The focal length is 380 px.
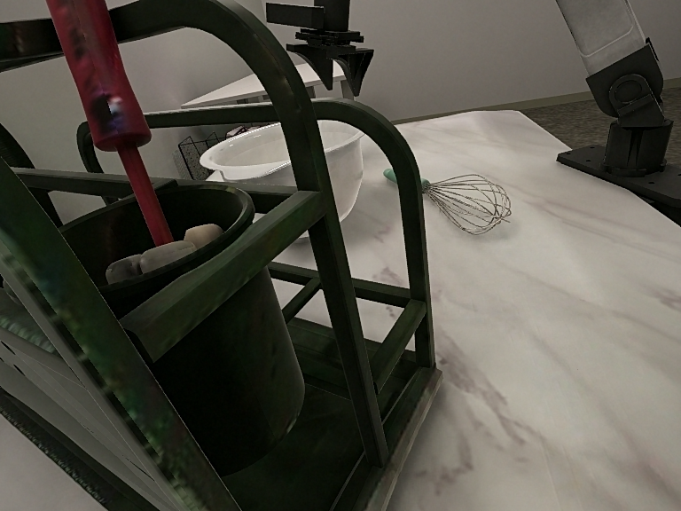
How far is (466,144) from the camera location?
0.736m

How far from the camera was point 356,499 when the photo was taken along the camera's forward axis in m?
0.204

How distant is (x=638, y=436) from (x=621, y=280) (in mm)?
161

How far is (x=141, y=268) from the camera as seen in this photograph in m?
0.123

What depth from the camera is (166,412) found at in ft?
0.297

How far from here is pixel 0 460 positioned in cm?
29.7

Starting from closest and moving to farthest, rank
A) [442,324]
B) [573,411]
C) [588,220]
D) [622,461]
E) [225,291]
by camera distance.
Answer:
[225,291], [622,461], [573,411], [442,324], [588,220]

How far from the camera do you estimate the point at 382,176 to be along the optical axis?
0.671 metres

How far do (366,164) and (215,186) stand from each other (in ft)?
2.030

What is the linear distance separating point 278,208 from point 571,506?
0.222m

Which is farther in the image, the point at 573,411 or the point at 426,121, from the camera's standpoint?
the point at 426,121

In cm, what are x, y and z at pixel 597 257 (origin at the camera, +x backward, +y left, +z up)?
(-37.5, -25.4, -0.2)

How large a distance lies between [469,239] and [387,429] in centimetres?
27.3

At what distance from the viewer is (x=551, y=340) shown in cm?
30.0

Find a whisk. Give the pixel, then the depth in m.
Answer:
[428, 185], 0.550 m

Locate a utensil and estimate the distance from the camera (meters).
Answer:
[121,133], 0.127 meters

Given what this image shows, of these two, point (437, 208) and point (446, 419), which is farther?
point (437, 208)

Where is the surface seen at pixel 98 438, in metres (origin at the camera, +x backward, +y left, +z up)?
(-0.174, 0.111, -0.084)

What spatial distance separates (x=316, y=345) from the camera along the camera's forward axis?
0.323m
